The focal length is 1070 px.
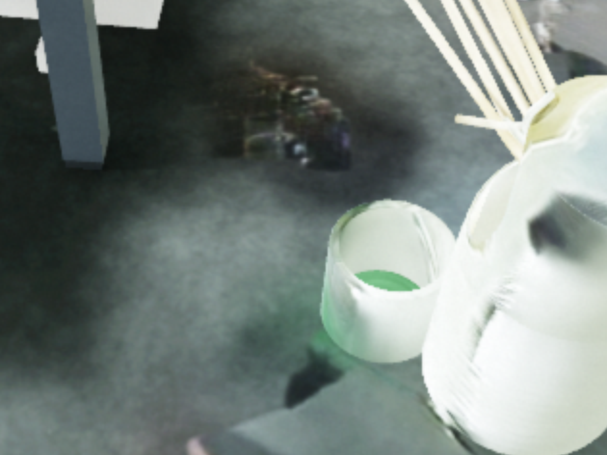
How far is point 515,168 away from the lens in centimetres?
86.5

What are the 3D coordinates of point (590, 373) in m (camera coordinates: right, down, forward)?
(0.214, 0.109, 0.798)

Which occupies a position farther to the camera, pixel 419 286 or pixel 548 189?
pixel 419 286

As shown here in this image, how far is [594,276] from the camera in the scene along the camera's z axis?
27.33 inches

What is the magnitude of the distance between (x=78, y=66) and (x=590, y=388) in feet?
1.770

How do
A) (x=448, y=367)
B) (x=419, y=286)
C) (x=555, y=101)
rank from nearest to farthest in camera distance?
1. (x=555, y=101)
2. (x=448, y=367)
3. (x=419, y=286)

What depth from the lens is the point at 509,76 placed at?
2.786 feet

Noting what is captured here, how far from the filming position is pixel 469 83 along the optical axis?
32.85 inches

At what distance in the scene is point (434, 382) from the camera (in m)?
0.915

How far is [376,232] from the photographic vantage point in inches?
38.88

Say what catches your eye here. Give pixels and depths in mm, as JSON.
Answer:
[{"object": "open container", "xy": [378, 280], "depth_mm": 1024}]

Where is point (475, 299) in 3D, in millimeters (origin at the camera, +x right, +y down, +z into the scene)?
(127, 54, 794)

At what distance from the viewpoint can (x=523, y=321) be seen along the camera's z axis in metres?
0.762

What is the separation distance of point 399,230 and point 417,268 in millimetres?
48

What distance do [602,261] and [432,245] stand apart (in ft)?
0.971

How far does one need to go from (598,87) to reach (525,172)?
0.074 m

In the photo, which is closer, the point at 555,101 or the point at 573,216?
the point at 573,216

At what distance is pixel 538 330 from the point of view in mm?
760
